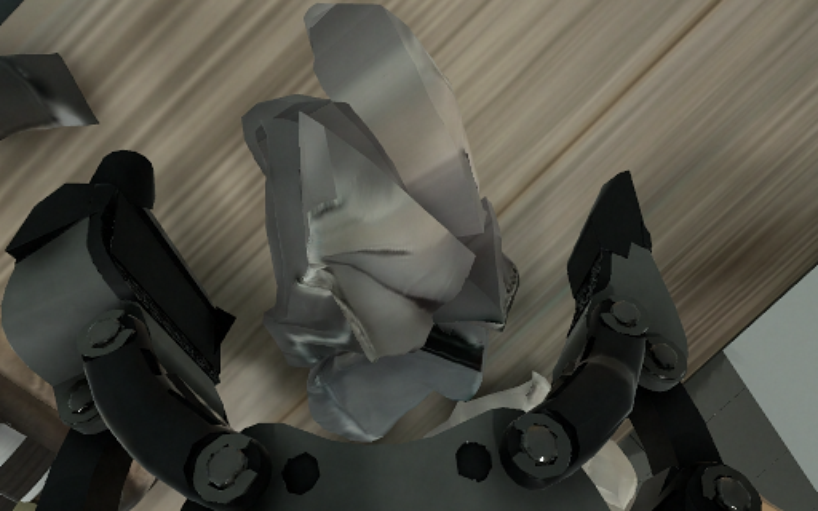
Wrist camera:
Operator: How far past the fingertips, in the pointing direction, is point x=43, y=58?
Robot: around 24 mm
Operator: Point x=10, y=114: how far in front of the fingers, along the direction the hand points?
Robot: around 15 mm
Operator: Does point x=43, y=58 appear on the right-hand side relative to the gripper? Return a boolean.
Robot: false
Operator: How deep is point x=56, y=109 relative to the fingertips, in the gripper's pointing direction?
Robot: around 19 mm
Operator: Please say whether point x=56, y=109 lies to the right of the robot's hand. Return a boolean.
Robot: false
